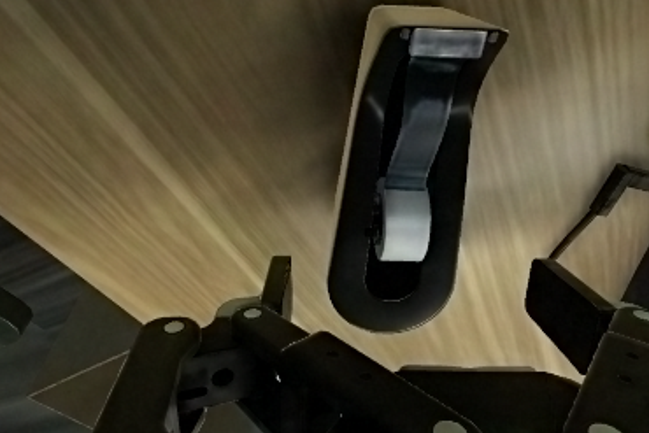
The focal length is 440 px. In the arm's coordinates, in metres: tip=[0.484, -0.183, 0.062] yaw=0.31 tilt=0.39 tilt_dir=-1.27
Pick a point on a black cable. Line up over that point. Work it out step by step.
Black cable: pixel (625, 179)
Spot straight below the gripper: (395, 217)
Gap right in the image ≈ 0.135 m
Gap up in the image ≈ -0.014 m (measured parallel to the ground, though from here the point appears above the landing spot)
Image right, in the arm's axes = (cos(yaw), sin(yaw)) = (cos(0.31), sin(0.31)) = (0.952, 0.305)
Image up, in the arm's axes = (-sin(yaw), cos(yaw)) = (-0.305, 0.952)
Move = gap right × image right + gap up × image up = 0.135 × (0.952, 0.305) + (-0.014) × (-0.305, 0.952) = (0.133, 0.028) m
New position = tip + move = (0.484, -0.183) + (0.133, 0.028) = (0.617, -0.155) m
Length of the move = √(0.133² + 0.028²) = 0.136 m
Lined up already (within 0.02 m)? 0.136 ≥ 0.02, so no
